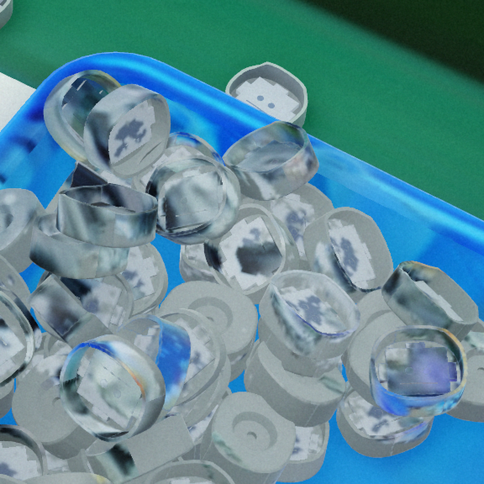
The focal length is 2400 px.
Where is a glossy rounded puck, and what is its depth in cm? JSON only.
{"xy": [99, 402], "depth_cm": 70.6}
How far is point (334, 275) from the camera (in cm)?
77.5
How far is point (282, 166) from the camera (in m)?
0.77
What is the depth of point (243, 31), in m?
0.88
